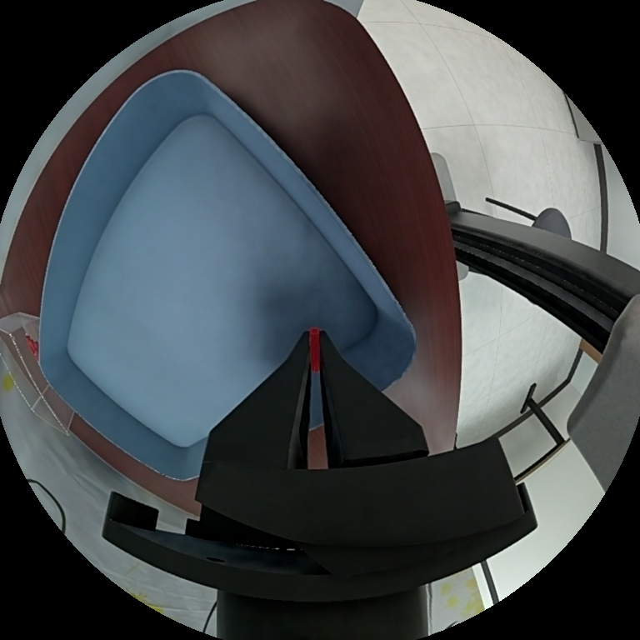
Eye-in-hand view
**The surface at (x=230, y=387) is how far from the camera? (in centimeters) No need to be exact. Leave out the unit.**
16

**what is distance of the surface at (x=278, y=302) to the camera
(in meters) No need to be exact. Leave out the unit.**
0.13

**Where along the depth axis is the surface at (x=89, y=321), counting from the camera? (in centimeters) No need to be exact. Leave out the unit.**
12

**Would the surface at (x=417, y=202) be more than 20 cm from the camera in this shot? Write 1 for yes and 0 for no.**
0

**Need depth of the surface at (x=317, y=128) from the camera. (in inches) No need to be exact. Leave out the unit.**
3

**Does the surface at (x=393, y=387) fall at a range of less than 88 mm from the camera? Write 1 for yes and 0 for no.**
0

